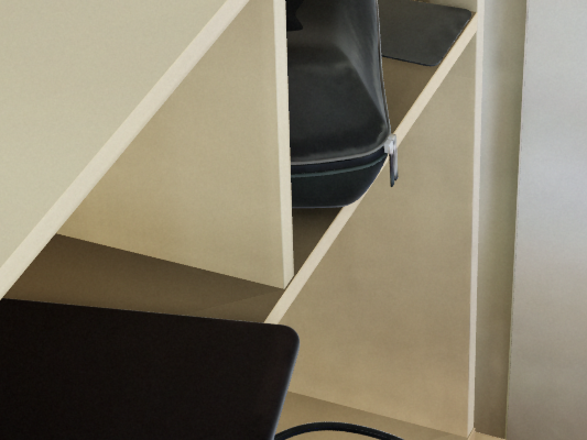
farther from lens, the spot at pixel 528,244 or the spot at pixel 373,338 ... spot at pixel 528,244
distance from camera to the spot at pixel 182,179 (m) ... 1.56
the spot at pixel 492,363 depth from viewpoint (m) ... 2.65
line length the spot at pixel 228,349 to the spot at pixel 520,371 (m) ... 1.10
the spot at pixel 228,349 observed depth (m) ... 1.51
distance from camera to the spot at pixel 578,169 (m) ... 2.37
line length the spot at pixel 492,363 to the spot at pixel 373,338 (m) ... 0.56
